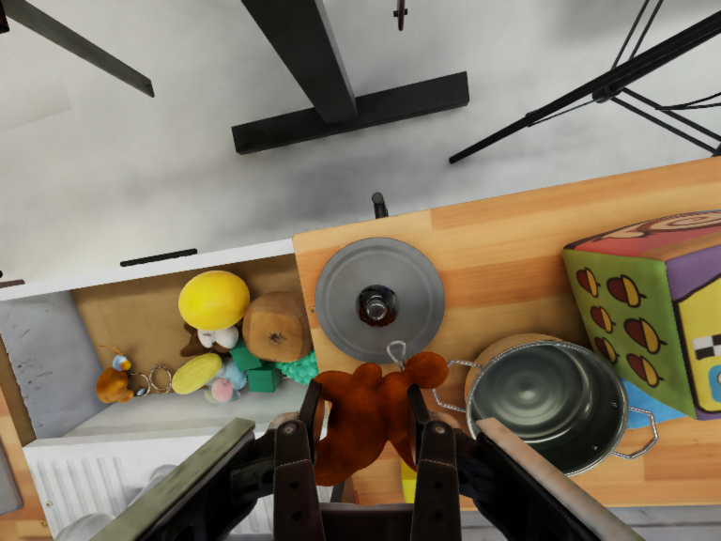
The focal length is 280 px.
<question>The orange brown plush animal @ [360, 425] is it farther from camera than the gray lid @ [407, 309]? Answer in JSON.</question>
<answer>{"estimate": false}</answer>
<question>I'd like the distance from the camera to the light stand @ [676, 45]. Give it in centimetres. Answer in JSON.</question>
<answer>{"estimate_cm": 37.3}</answer>
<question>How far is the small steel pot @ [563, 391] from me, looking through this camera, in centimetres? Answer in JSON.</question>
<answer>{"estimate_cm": 20.7}</answer>
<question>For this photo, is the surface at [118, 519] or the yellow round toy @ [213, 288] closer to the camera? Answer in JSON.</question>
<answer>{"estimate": "surface at [118, 519]"}</answer>
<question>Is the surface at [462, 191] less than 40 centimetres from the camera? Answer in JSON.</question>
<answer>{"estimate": false}</answer>
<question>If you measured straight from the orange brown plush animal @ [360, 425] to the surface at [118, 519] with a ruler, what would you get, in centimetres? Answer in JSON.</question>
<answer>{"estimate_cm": 8.8}</answer>
